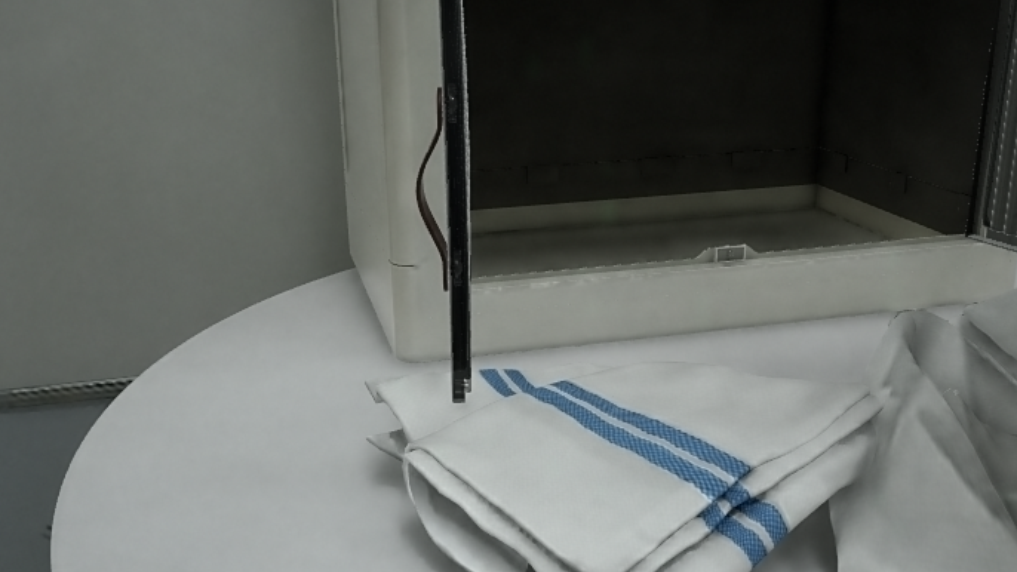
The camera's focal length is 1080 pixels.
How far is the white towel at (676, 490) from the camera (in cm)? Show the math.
Real size ≈ 18.1 cm
Endpoints: (404, 482), (831, 495)
Size in pixels = √((831 − 404)² + (495 − 482)²) = 427 px
Depth = focal length × real size ÷ size in pixels = 1080 × 18.1 ÷ 427 = 45.8 cm
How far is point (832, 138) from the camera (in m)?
1.021
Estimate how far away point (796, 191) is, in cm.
105.6
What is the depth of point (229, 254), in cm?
103.6
